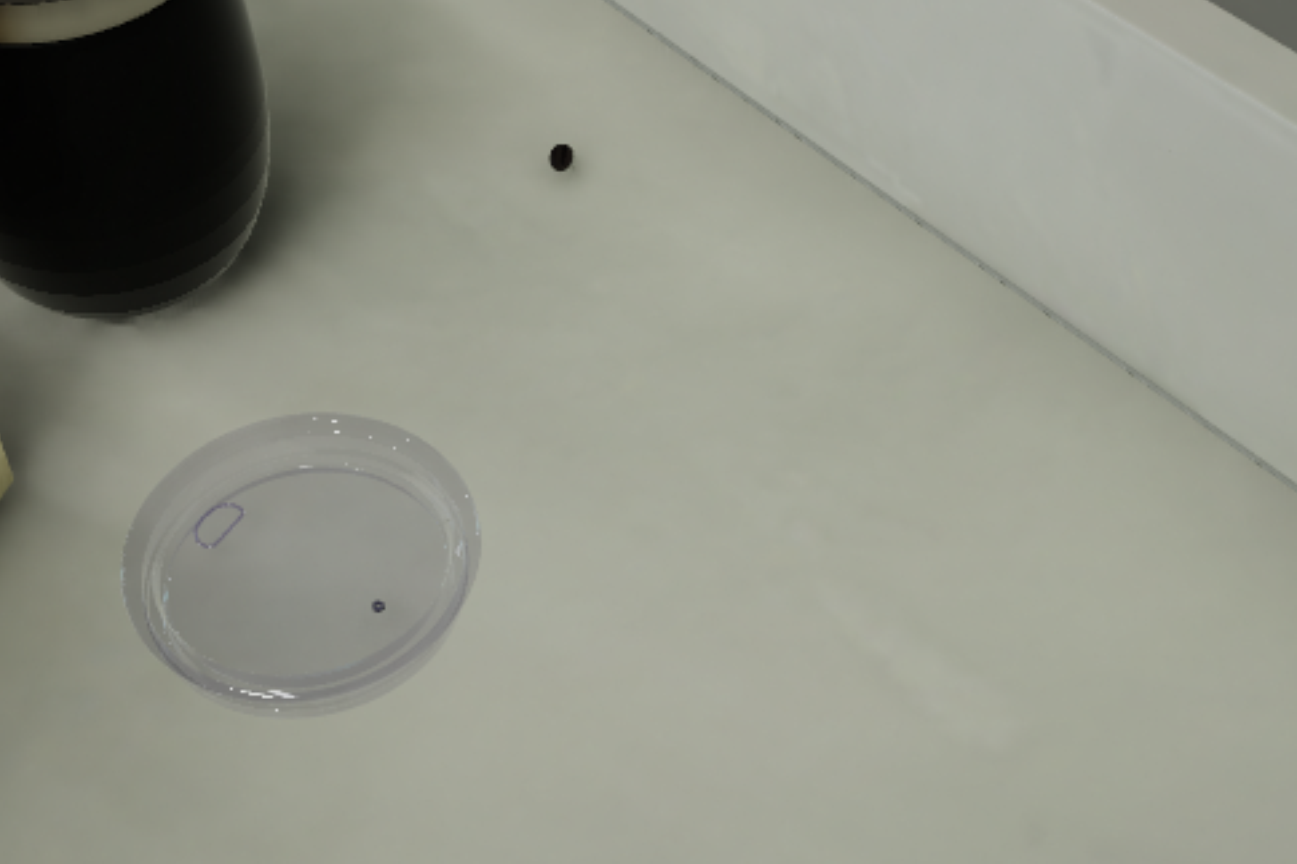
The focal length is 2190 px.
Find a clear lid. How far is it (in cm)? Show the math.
Position in the image: (375, 538)
Edges: (183, 681), (423, 441)
Size in the image = √((423 - 183)² + (681 - 441)²) = 339 px
Physical size ≈ 8.1 cm
Distance from the camera = focal length · physical size / size in the image = 2190 · 8.1 / 339 = 52.3 cm
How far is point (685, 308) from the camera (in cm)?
58.0
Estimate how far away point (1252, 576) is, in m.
0.526
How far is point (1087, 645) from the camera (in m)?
0.511
